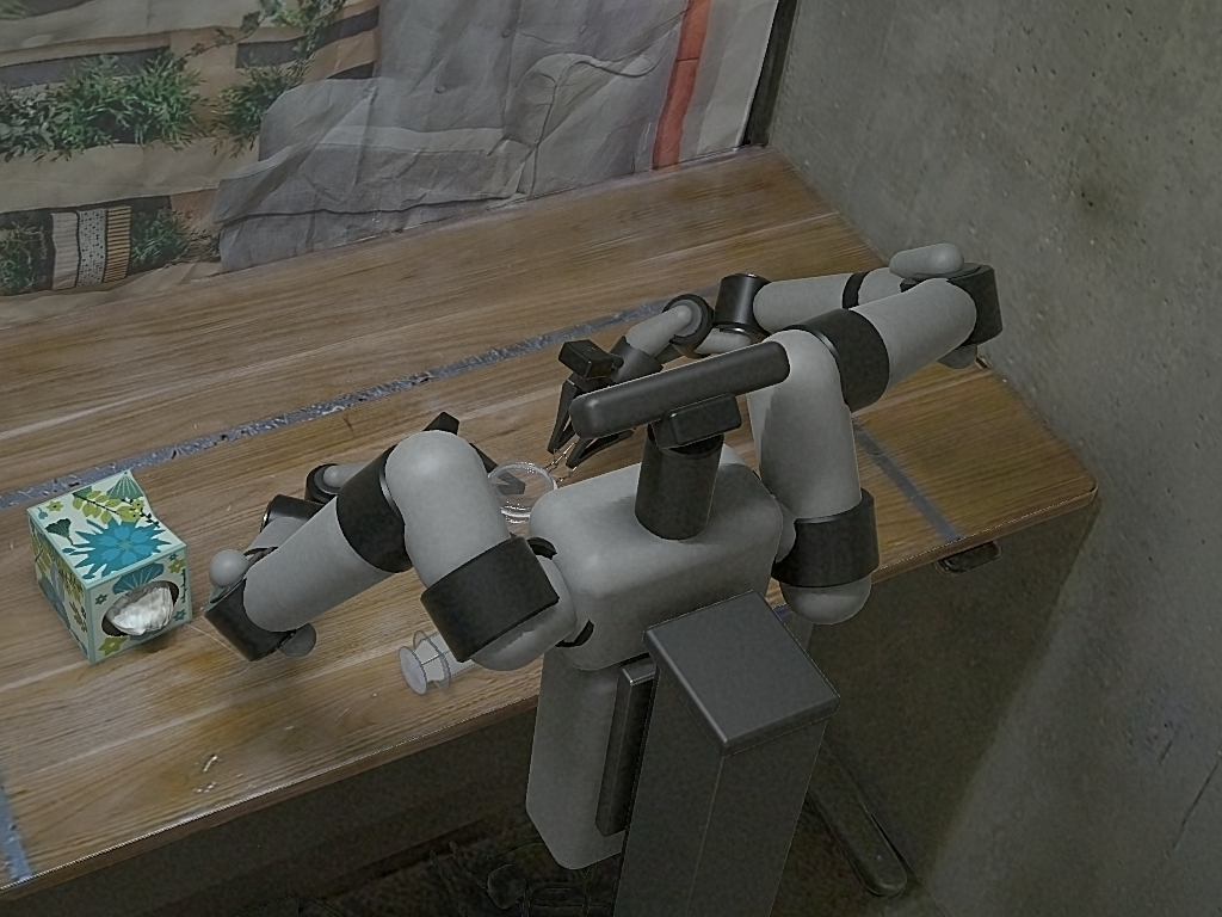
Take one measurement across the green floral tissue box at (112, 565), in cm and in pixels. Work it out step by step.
Physical size: about 16.6 cm
Edges: (77, 489), (146, 640)
Apparent size = sqrt((146 - 77)^2 + (640 - 489)^2) = 166 px
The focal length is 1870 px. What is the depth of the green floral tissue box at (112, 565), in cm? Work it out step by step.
Distance = focal length * physical size / apparent size = 1870 * 16.6 / 166 = 187.0 cm
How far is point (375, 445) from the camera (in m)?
2.117
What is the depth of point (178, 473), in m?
2.055
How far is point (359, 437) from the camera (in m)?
2.124
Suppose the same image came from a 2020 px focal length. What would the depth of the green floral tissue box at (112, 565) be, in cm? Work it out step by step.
Distance = focal length * physical size / apparent size = 2020 * 16.6 / 166 = 202.0 cm
